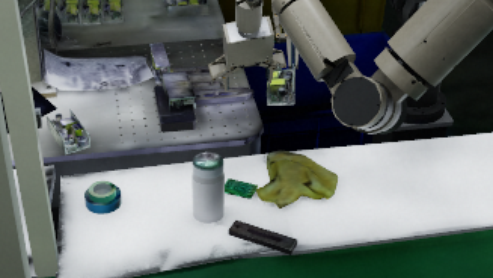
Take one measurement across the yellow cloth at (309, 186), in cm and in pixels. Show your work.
Physical span ≈ 12.9 cm
Opposite edges: (268, 174), (334, 194)
Span in pixels = √((334 - 268)² + (194 - 174)²) = 69 px
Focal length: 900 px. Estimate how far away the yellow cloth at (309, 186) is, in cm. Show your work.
Depth = focal length · physical span / span in pixels = 900 · 12.9 / 69 = 168.3 cm
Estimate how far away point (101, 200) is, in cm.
158.3
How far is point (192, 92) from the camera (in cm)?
178.2
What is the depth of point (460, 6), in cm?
127.8
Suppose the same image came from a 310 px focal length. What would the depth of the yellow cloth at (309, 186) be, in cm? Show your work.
Depth = focal length · physical span / span in pixels = 310 · 12.9 / 69 = 58.0 cm
